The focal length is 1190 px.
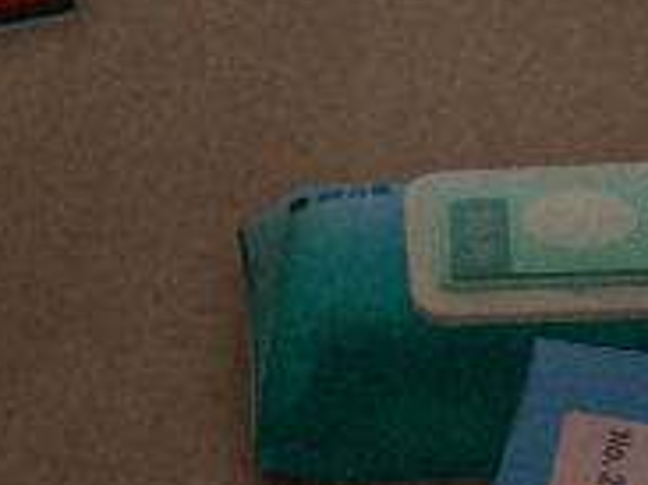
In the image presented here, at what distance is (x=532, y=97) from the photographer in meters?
0.468

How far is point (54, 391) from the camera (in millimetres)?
376

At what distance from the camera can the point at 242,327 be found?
0.388 meters

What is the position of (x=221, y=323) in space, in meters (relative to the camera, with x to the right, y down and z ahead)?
(-0.033, 0.027, 0.391)

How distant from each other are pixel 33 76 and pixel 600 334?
30.3cm

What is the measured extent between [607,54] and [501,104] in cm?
5.5

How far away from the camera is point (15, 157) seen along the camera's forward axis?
18.66 inches

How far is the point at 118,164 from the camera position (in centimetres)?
46.3

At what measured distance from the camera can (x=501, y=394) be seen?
31.4 centimetres

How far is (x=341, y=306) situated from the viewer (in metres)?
0.326

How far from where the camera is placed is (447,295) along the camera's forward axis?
1.041 ft

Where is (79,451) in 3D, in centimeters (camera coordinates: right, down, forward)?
(-7.2, 6.2, 35.6)

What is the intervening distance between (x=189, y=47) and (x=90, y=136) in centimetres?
7.0

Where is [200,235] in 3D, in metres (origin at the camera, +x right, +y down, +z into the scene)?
(-0.044, -0.003, 0.426)

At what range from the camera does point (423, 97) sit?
476 millimetres
